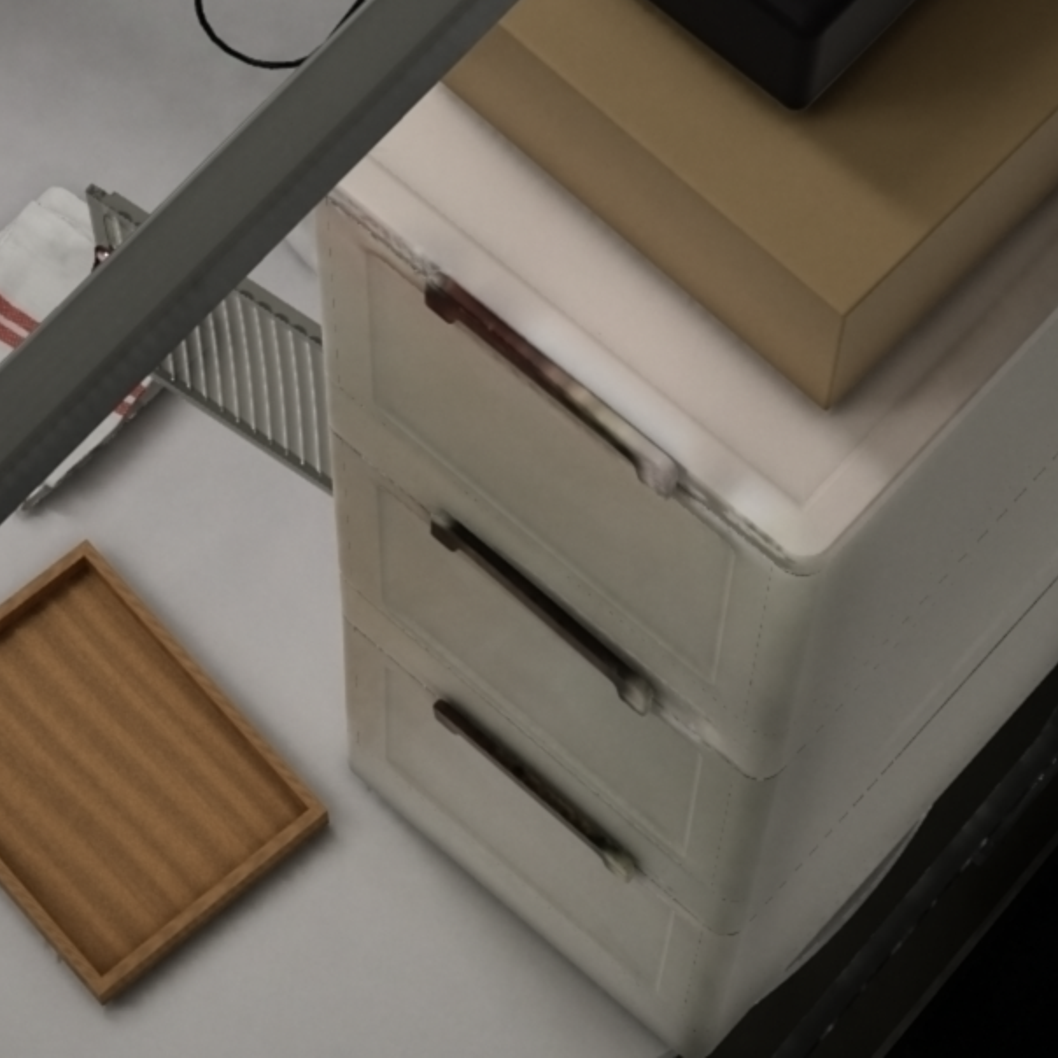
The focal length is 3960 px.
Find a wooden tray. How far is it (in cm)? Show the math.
Location: (233, 887)
Edge pixels: (98, 992), (315, 816)
Span in the image = √((315 − 98)² + (992 − 816)²) = 279 px
Real span ≈ 17.1 cm
Distance from the camera = focal length × real span ÷ span in the image = 3960 × 17.1 ÷ 279 = 242.7 cm
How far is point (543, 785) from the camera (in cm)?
220.3
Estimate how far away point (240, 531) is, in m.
2.560
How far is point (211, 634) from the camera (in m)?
2.529
